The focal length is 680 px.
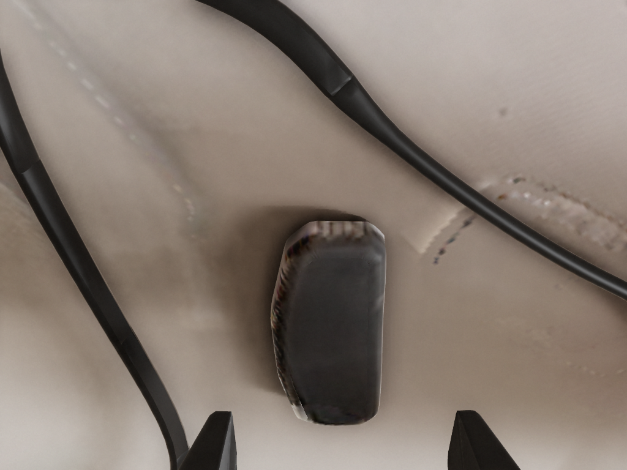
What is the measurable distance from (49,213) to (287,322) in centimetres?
4.5

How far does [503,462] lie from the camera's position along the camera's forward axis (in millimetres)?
94

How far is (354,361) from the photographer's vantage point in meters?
0.128

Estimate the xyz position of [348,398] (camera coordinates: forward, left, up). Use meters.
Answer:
(0.134, -0.007, -0.032)

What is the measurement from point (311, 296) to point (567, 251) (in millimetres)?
43

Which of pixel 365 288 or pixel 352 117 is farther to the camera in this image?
pixel 365 288

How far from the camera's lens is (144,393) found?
124 mm

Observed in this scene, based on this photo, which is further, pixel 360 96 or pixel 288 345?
pixel 288 345

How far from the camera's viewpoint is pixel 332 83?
8.7 cm

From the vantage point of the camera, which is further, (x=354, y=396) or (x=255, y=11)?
(x=354, y=396)

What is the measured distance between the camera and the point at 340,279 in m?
0.115

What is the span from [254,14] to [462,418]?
0.220 feet

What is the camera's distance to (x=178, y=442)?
0.448ft

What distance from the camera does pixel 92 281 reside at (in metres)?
0.107

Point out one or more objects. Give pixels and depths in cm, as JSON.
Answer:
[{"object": "black cord", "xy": [331, 75], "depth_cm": 8.6}, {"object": "dark grey block", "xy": [319, 358], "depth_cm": 12.7}]

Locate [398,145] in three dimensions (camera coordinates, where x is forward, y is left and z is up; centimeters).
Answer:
(9.3, -1.2, 1.2)

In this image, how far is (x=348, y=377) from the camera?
0.130m
